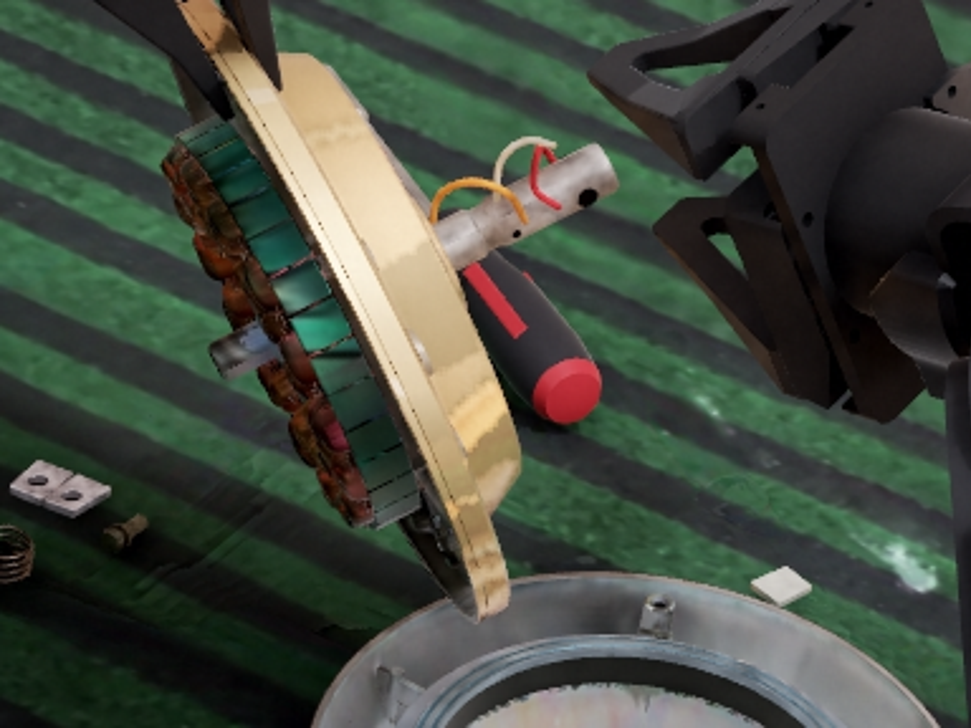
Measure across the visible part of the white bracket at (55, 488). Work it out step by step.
Physical size ~ 2.7 cm
Edge pixels: (20, 475), (95, 503)
Size in the image = sqrt((95 - 20)**2 + (503 - 475)**2) = 80 px
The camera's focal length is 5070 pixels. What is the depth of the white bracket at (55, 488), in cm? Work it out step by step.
Distance = focal length * physical size / size in the image = 5070 * 2.7 / 80 = 171.1 cm
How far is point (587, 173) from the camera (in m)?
1.44
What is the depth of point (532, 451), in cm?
167.1
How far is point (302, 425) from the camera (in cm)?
145.8
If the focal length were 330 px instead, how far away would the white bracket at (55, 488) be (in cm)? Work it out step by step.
Distance = focal length * physical size / size in the image = 330 * 2.7 / 80 = 11.1 cm
